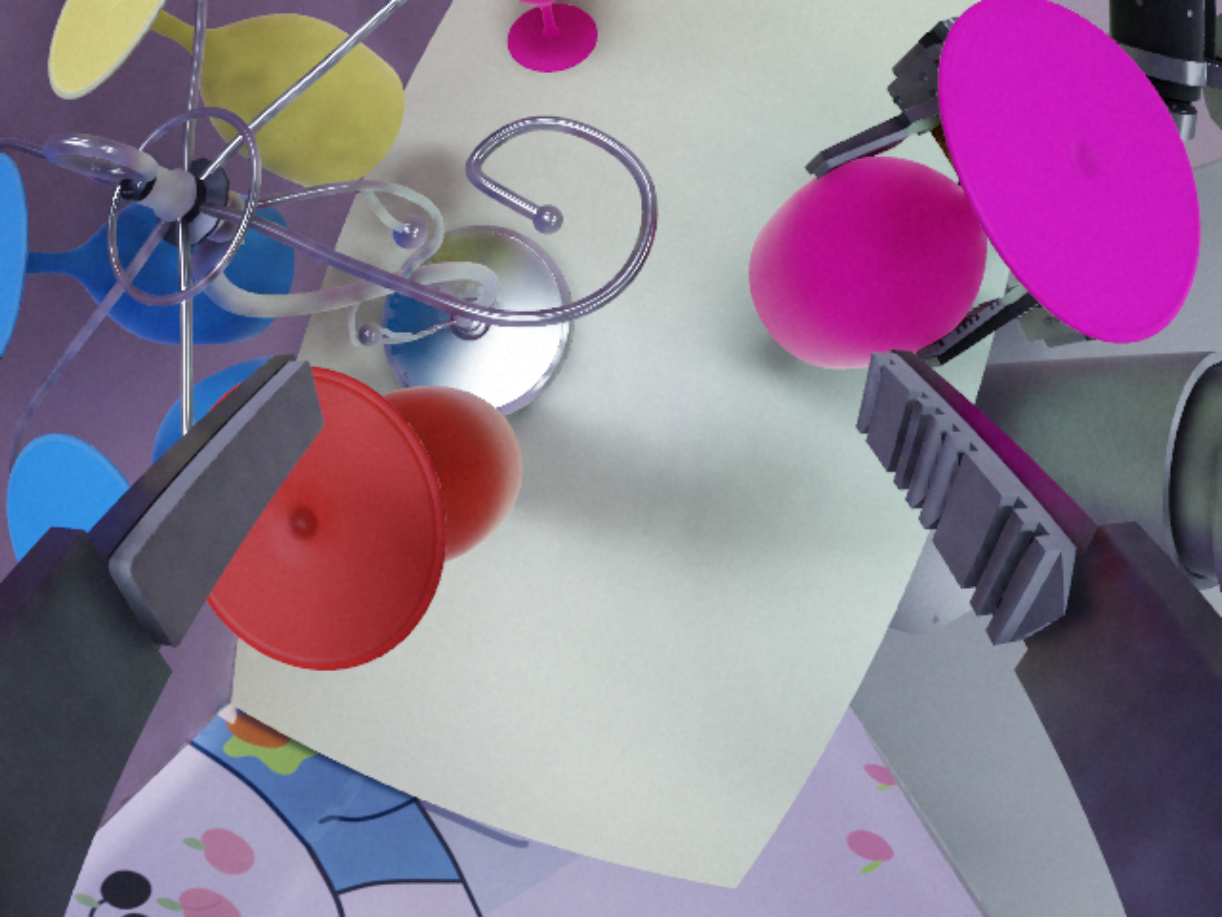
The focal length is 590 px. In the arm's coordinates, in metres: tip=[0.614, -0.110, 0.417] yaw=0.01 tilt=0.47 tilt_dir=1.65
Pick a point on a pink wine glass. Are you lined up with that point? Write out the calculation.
Pink wine glass: pixel (1079, 205)
Going straight down, the gripper lands at: (617, 395)
Offset right in the image ≈ 0.093 m
Offset up in the image ≈ 0.038 m
Image right, in the arm's axes = (cos(yaw), sin(yaw)) = (cos(0.01), sin(0.01)) = (1.000, 0.010)
Image up, in the arm's axes = (-sin(yaw), cos(yaw)) = (-0.010, 1.000)
Move = offset right × image right + offset up × image up = 0.093 × (1.000, 0.010) + 0.038 × (-0.010, 1.000) = (0.093, 0.039) m
New position = tip + move = (0.614, -0.110) + (0.093, 0.039) = (0.707, -0.071) m
Length of the move = √(0.093² + 0.039²) = 0.101 m
Lined up (within 0.02 m)? 0.101 ≥ 0.02, so no
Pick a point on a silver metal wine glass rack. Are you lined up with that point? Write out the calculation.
Silver metal wine glass rack: pixel (449, 331)
Going straight down, the gripper lands at: (617, 395)
Offset right in the image ≈ -0.122 m
Offset up in the image ≈ 0.048 m
Image right, in the arm's axes = (cos(yaw), sin(yaw)) = (cos(0.01), sin(0.01)) = (1.000, 0.010)
Image up, in the arm's axes = (-sin(yaw), cos(yaw)) = (-0.010, 1.000)
Move = offset right × image right + offset up × image up = -0.122 × (1.000, 0.010) + 0.048 × (-0.010, 1.000) = (-0.122, 0.047) m
New position = tip + move = (0.614, -0.110) + (-0.122, 0.047) = (0.492, -0.063) m
Length of the move = √((-0.122)² + 0.047²) = 0.131 m
Lined up (within 0.02 m)? 0.131 ≥ 0.02, so no
